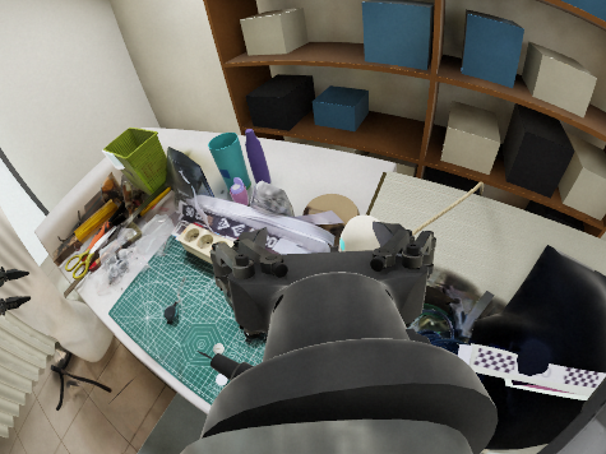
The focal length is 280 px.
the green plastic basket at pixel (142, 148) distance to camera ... 0.673 m
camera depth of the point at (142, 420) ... 0.965 m
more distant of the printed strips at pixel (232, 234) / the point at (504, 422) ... the printed strips at pixel (232, 234)
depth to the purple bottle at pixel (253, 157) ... 0.653 m
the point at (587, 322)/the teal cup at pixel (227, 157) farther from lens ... the teal cup at pixel (227, 157)
